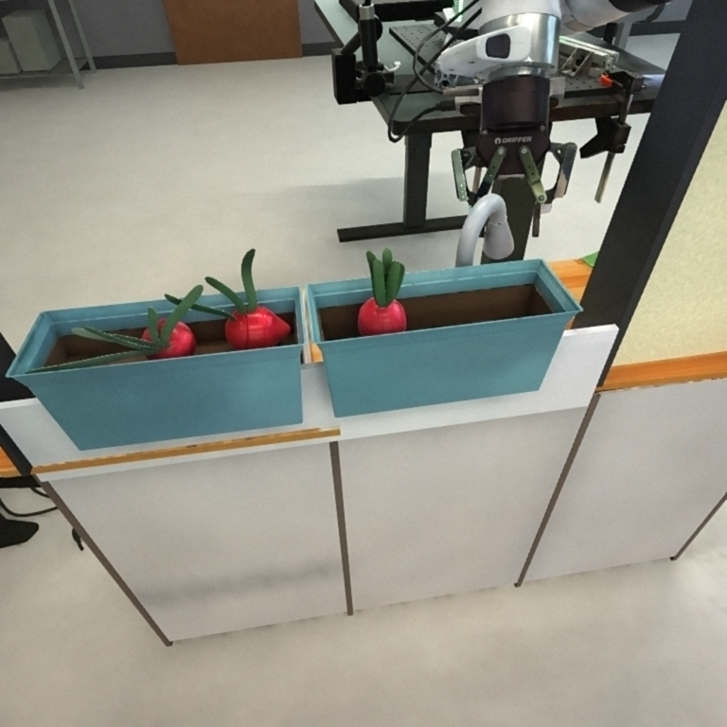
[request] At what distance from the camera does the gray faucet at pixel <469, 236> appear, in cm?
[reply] about 56.1 centimetres
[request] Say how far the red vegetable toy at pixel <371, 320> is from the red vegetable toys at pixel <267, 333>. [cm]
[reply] about 10.3 centimetres
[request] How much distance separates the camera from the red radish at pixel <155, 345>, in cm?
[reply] about 49.0 centimetres
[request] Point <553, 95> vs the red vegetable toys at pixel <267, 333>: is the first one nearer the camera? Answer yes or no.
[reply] no
